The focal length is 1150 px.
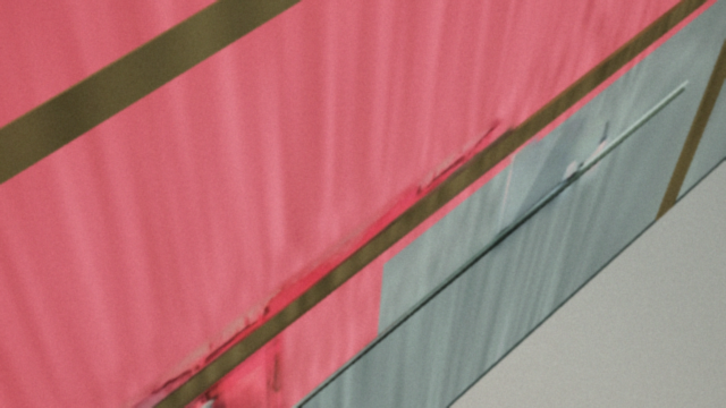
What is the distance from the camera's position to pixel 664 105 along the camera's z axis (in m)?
2.985

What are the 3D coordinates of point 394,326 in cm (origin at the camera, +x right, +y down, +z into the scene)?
(6.9, 27.3, 253.9)

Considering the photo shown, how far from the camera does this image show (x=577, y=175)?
2.829 meters

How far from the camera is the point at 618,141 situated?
9.526 ft

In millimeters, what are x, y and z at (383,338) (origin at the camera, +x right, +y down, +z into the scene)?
(46, 296, 2525)

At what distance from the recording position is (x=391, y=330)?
2.533 m

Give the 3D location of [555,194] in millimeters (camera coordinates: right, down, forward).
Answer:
(468, -23, 2789)

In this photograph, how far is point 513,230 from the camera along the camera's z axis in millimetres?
2716

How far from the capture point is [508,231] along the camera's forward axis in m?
2.713

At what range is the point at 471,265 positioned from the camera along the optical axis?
2.651 meters

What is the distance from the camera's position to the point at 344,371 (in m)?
2.471

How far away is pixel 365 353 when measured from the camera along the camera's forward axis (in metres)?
2.499
